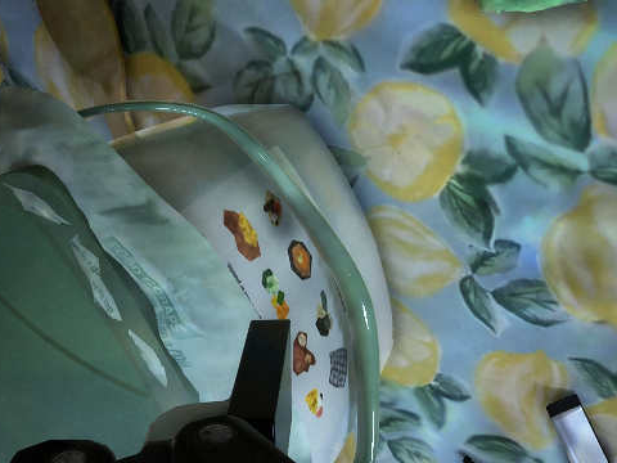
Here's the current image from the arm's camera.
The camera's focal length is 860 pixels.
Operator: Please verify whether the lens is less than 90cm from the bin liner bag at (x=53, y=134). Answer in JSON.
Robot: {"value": true}
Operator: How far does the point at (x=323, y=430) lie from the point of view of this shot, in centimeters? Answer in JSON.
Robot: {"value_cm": 48.8}
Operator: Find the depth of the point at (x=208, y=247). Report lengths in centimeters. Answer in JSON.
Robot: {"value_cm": 38.9}
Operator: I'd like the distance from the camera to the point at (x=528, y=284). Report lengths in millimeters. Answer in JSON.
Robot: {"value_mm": 506}
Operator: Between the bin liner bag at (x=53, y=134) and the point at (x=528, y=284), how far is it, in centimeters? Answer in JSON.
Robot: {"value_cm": 28.4}
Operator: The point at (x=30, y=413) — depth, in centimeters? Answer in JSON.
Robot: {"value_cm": 41.0}
